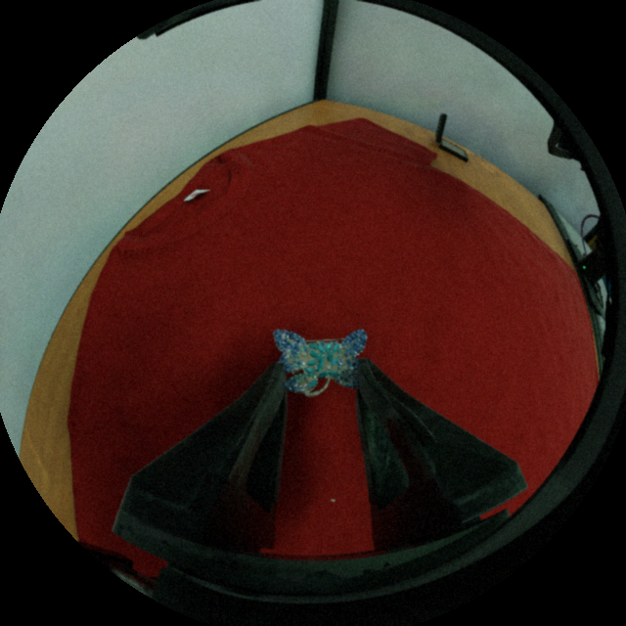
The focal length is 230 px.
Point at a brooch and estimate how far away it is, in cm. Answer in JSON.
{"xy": [334, 358], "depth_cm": 9.2}
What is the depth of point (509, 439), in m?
0.109
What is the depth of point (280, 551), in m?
0.077
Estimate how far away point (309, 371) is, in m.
0.088
